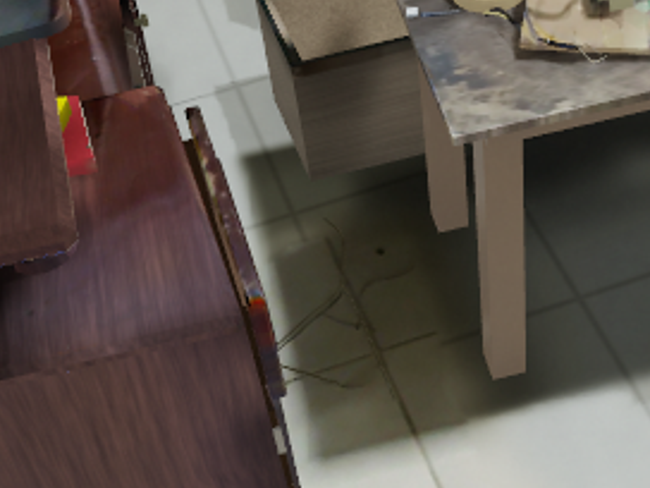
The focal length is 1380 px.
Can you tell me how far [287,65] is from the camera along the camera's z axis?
6.446 ft

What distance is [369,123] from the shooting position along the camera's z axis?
2049 mm

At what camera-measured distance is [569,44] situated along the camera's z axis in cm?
144.9

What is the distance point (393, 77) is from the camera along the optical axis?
78.73 inches

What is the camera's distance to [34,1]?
3.967 feet

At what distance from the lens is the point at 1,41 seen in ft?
3.885

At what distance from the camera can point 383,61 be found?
1974 millimetres

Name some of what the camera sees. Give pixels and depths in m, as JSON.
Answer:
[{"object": "flat tan board", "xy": [612, 13], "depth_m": 1.457}]

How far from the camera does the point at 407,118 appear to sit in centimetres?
206.0
